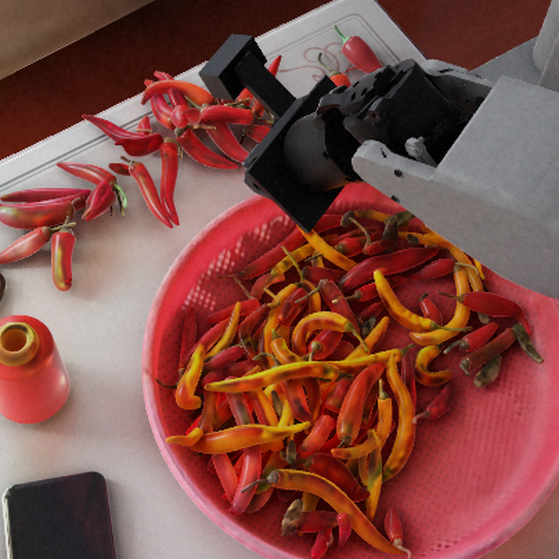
By what amount is the surface at 320,262 deeper than the red thread spool at pixel 22,367? Reply in plain English.
Along the optical axis, the surface at 320,262 lies beyond the red thread spool at pixel 22,367 by 13.8 centimetres.

From the camera, how far is the surface at 312,479? Reply in plain English.
The camera sees the surface at 312,479 at a depth of 91.0 centimetres.

what depth is the yellow chili at pixel 300,335 at
Reply in plain English.
The depth of the yellow chili at pixel 300,335 is 98.4 centimetres.

Where along the depth axis is the surface at 403,244, counting from the camera? Reply in plain English.
From where the picture was taken, the surface at 403,244 is about 105.0 centimetres away.

How much is the distance from the red thread spool at pixel 22,367 to the yellow chili at pixel 300,335? Reply in plain English.
The distance of the red thread spool at pixel 22,367 from the yellow chili at pixel 300,335 is about 23.7 centimetres.

Estimate depth: the surface at 493,179. Reply in plain English.
The image puts the surface at 493,179 at a depth of 68.0 centimetres.

